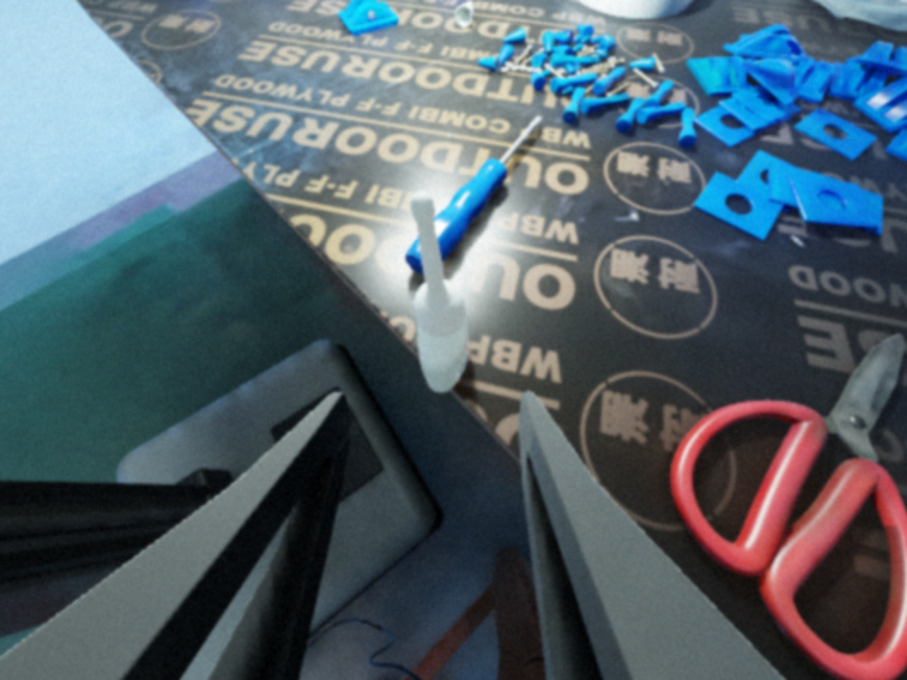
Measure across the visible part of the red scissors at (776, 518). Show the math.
Physical span ≈ 8.4 cm
Opposite edges: (686, 526), (905, 509)
Span in pixels = √((905 − 686)² + (526 − 509)²) = 220 px
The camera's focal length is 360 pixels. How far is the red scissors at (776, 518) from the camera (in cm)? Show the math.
Distance = focal length × physical span ÷ span in pixels = 360 × 8.4 ÷ 220 = 13.7 cm
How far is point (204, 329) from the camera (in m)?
1.050
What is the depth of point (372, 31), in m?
0.313
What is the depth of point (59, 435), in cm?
91.0
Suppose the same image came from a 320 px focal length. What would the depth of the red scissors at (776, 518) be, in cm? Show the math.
Distance = focal length × physical span ÷ span in pixels = 320 × 8.4 ÷ 220 = 12.2 cm
